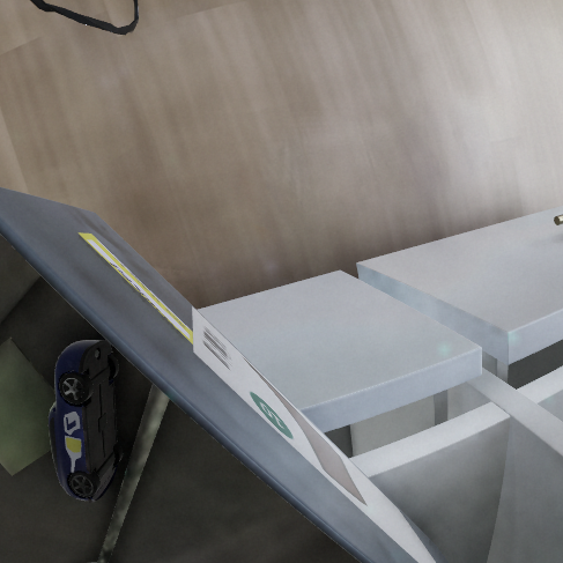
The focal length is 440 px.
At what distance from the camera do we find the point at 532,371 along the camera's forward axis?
0.582 metres

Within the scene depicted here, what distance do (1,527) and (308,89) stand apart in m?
0.582

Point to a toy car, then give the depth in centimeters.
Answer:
(82,373), 14.4 centimeters

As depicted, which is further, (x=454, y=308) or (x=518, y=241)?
(x=518, y=241)

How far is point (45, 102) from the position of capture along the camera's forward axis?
48.1 centimetres

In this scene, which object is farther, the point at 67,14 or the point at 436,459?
the point at 67,14

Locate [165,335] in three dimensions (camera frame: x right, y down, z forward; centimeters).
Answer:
(-2.6, 1.2, 9.5)

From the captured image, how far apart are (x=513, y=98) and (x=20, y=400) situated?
0.793 m

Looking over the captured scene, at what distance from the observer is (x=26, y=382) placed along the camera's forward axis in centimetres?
16.7

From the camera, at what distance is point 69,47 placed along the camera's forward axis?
1.555 ft

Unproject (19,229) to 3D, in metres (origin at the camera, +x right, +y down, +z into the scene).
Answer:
(-0.044, -0.010, 0.064)

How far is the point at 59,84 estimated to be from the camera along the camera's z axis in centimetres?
48.1

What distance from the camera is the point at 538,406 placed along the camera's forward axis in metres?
0.228

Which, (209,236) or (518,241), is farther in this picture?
(209,236)

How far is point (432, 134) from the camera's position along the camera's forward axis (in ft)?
2.025

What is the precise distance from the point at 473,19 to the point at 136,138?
1.885 feet

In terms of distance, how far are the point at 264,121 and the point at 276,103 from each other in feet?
0.104

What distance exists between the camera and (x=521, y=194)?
0.677m
